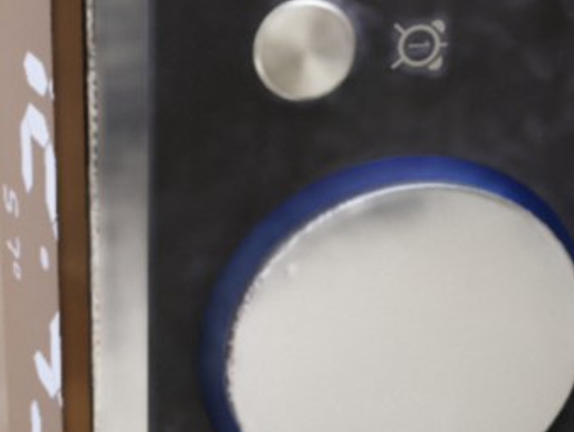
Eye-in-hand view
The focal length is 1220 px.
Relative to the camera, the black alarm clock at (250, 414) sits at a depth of 129 millimetres.
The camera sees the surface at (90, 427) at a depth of 128 millimetres.
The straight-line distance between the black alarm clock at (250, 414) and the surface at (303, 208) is 23 millimetres.
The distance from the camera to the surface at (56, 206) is 128 millimetres.
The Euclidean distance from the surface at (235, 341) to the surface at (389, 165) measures 24 millimetres.
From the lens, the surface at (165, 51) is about 116 millimetres away.
